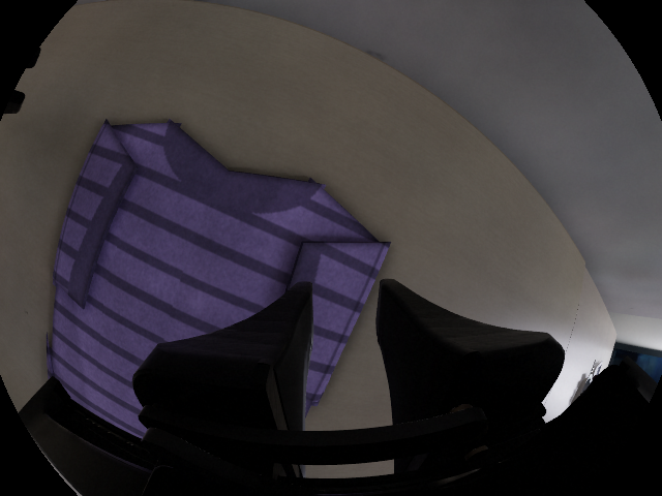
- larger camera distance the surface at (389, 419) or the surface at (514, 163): The surface at (514, 163).
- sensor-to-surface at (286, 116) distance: 16.3 centimetres.
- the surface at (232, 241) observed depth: 14.9 centimetres.
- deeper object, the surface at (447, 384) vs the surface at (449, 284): The surface at (449, 284).
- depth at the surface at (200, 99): 14.4 centimetres.
